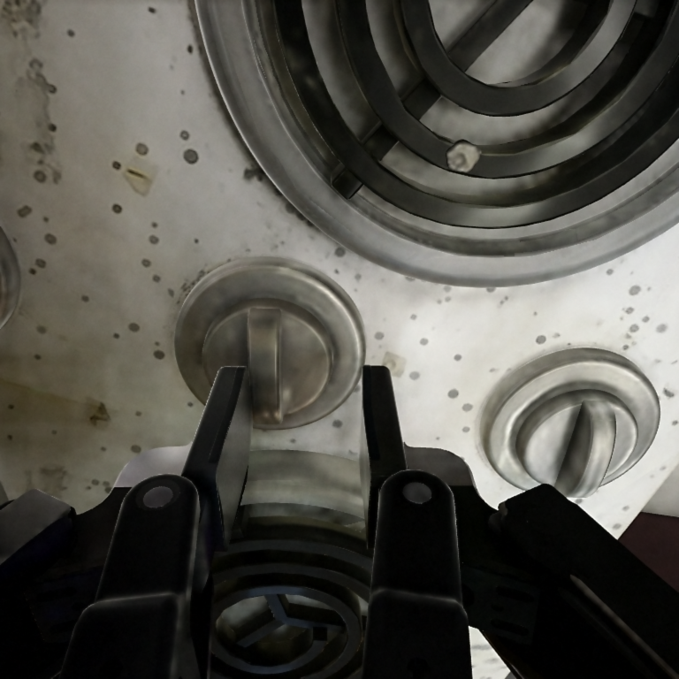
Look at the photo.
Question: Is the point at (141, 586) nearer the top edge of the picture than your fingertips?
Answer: No.

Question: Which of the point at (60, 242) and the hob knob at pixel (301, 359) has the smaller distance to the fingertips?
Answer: The hob knob at pixel (301, 359), it's closer.

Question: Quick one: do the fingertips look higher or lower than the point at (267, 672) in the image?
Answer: In the image, the fingertips appear higher than the point at (267, 672).

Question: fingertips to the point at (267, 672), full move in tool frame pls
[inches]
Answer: About 0.7 inches left, 5.0 inches down and 0.2 inches forward.

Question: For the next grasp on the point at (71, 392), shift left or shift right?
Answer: The point at (71, 392)? left.

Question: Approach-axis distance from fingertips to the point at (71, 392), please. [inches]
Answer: The point at (71, 392): 0.9 inches.

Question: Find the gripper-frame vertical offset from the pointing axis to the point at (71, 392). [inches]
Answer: The up/down move of the end effector in its own frame that lines it up with the point at (71, 392) is 0.5 inches down.

